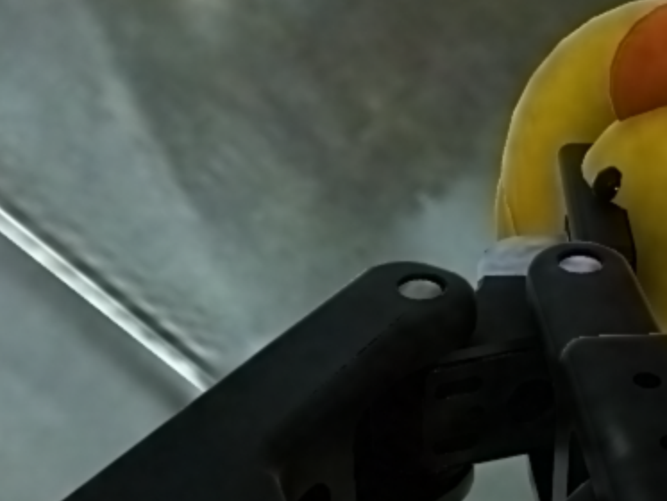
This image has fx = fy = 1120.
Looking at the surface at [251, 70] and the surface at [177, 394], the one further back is the surface at [177, 394].
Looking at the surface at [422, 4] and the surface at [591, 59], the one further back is the surface at [422, 4].
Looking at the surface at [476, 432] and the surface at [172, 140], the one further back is the surface at [172, 140].
